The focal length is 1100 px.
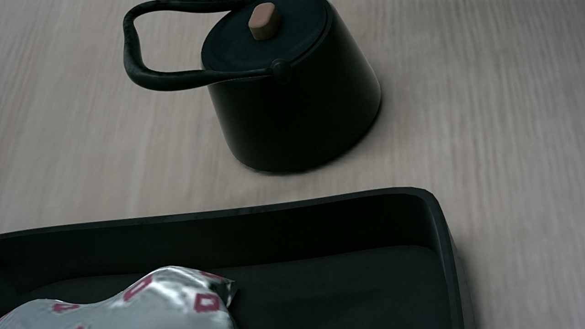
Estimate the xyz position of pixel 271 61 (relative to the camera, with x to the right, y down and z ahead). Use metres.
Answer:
(-0.011, -0.053, 0.570)

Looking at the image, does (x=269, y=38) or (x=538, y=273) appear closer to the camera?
(x=538, y=273)

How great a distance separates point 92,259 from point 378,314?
166mm

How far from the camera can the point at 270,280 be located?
1.794 ft

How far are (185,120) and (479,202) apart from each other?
0.21 m

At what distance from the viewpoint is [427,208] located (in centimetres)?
50.5

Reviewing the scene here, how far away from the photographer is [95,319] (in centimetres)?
51.6

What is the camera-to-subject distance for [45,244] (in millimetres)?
586

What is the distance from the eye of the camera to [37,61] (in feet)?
2.55

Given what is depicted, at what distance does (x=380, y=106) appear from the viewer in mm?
617

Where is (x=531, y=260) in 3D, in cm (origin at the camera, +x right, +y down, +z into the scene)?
(10.9, 4.4, 50.5)

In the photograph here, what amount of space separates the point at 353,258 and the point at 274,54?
11.6 cm

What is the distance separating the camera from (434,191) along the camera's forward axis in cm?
55.7

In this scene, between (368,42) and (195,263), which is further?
(368,42)

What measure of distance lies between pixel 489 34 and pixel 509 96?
0.185 feet

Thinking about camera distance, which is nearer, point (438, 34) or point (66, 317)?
point (66, 317)

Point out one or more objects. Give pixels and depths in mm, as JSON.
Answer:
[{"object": "black teapot", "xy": [334, 74], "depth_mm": 577}]

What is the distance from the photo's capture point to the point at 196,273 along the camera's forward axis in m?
0.53
